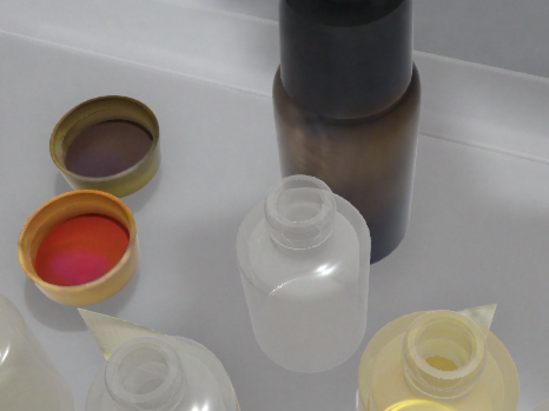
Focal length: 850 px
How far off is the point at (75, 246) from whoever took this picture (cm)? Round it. 20 centimetres
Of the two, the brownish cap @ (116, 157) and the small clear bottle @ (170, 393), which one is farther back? the brownish cap
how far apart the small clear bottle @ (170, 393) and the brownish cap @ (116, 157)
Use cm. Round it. 9 centimetres
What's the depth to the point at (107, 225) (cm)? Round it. 20 centimetres
